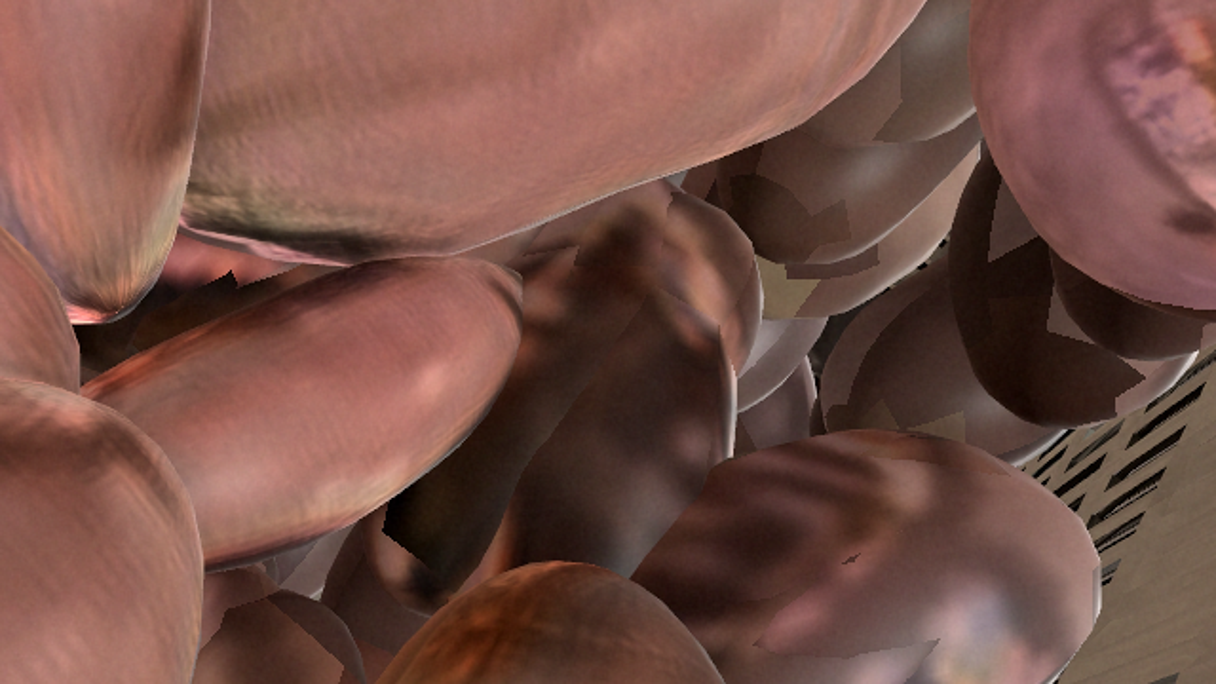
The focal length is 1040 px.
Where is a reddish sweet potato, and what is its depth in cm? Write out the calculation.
Position in the image: (350, 420)
Edges: (281, 292), (378, 507)
Size in the image = √((378 − 281)² + (507 − 292)²) = 236 px
Actual size ≈ 3.4 cm
Depth = focal length × actual size ÷ size in the image = 1040 × 3.4 ÷ 236 = 15.0 cm
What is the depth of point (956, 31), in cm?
18.9
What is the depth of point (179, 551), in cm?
10.4
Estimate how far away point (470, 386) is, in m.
0.164
